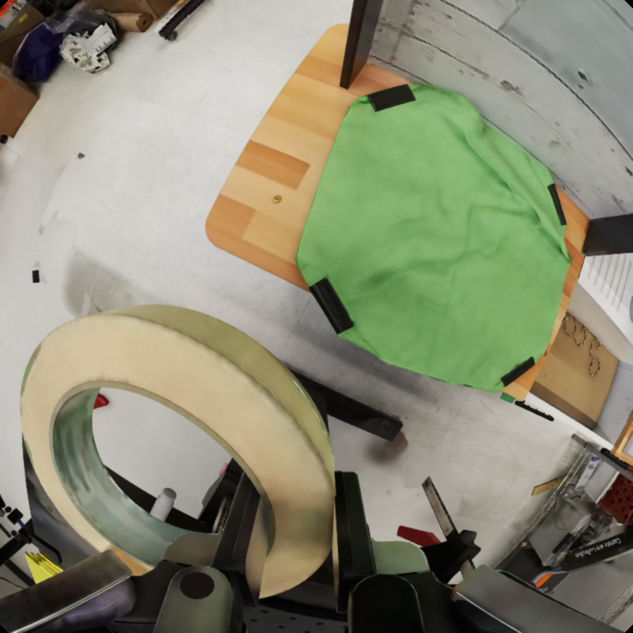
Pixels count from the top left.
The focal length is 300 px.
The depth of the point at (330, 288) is 25.7 cm.
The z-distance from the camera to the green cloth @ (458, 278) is 27.0 cm.
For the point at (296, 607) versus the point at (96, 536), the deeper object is the point at (296, 607).
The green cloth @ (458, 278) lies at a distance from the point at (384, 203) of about 10.1 cm.
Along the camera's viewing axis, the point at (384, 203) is 25.7 cm out.
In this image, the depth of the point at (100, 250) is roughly 81.6 cm.
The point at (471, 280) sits 27.0 cm from the camera.
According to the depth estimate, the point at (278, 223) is 26.2 cm from the camera.
